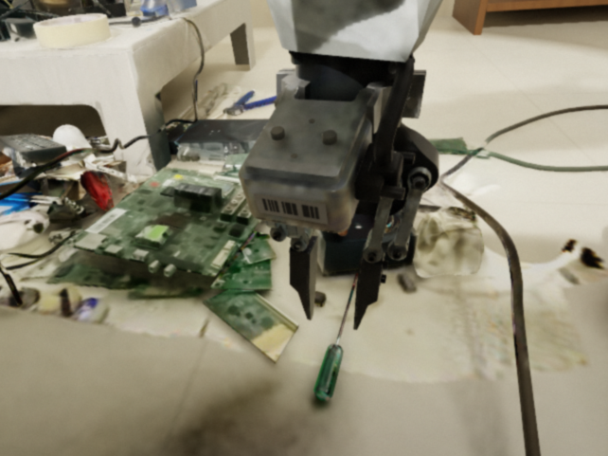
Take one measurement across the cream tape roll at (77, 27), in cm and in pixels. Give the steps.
Physical span ≈ 8.7 cm
Edge pixels: (37, 37), (108, 25)
Span in pixels = sqrt((108 - 37)^2 + (37 - 25)^2) = 72 px
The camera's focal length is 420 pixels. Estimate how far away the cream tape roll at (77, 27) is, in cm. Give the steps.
Distance from the camera = focal length * physical span / span in pixels = 420 * 8.7 / 72 = 50.7 cm
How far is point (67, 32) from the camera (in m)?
0.50
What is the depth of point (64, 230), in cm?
47.1
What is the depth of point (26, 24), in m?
0.57
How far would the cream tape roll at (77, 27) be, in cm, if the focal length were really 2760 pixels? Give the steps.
Distance from the camera = focal length * physical span / span in pixels = 2760 * 8.7 / 72 = 333.5 cm
